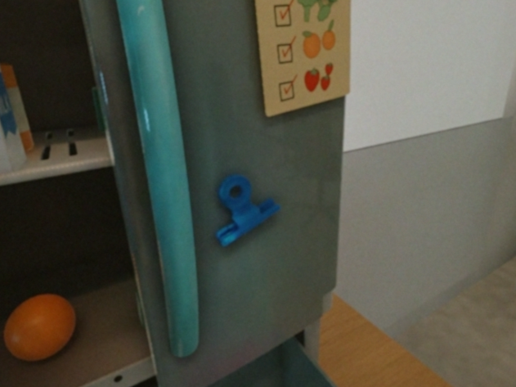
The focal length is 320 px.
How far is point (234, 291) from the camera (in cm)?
23.9
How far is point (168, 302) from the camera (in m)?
0.192
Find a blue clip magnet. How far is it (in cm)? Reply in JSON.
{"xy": [249, 218], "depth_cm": 21.7}
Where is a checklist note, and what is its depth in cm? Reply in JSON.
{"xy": [293, 74], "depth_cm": 21.0}
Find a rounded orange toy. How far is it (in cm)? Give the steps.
Pixel: (47, 330)
Edge pixels: (18, 306), (60, 348)
Span in pixels = sqrt((60 - 18)**2 + (348 - 306)**2) = 59 px
Actual span ~ 4.8 cm
Distance = focal length * actual span / span in pixels = 320 * 4.8 / 59 = 26.0 cm
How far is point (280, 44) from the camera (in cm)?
19.8
